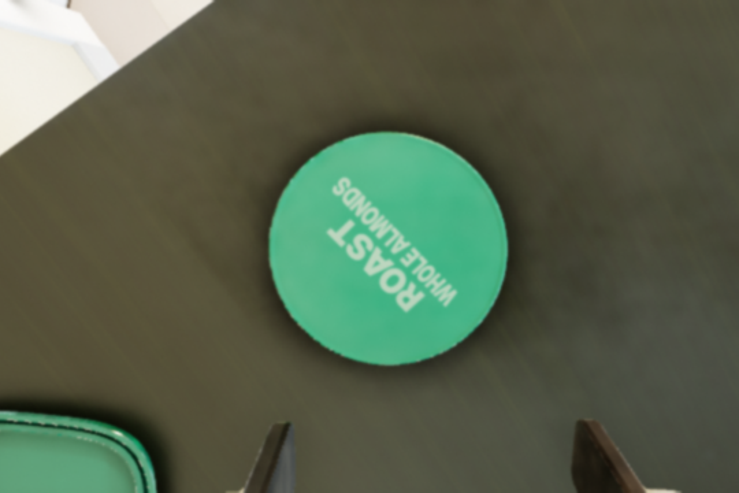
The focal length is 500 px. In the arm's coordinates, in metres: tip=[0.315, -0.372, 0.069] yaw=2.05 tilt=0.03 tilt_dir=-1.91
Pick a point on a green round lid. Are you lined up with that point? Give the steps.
Green round lid: pixel (366, 262)
Spot straight below the gripper: (426, 369)
Gap right in the picture ≈ -0.023 m
Gap up in the picture ≈ 0.046 m
Picture right, in the arm's axes = (cos(yaw), sin(yaw)) = (cos(2.05), sin(2.05)) = (-0.461, 0.887)
Picture up, in the arm's axes = (-sin(yaw), cos(yaw)) = (-0.887, -0.461)
Move = gap right × picture right + gap up × picture up = -0.023 × (-0.461, 0.887) + 0.046 × (-0.887, -0.461) = (-0.030, -0.042) m
Target = tip + move = (0.315, -0.372) + (-0.030, -0.042) = (0.285, -0.414) m
Length of the move = √((-0.030)² + (-0.042)²) = 0.052 m
Lined up (within 0.02 m)? 0.052 ≥ 0.02, so no
